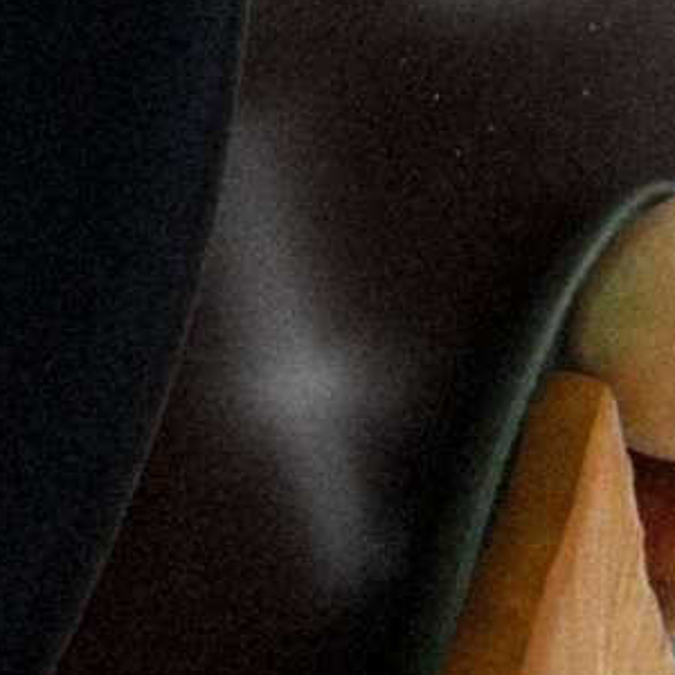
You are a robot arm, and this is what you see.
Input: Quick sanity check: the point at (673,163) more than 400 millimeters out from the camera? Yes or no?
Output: No
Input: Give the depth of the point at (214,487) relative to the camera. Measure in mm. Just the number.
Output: 119
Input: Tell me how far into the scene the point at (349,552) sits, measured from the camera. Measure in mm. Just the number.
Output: 149
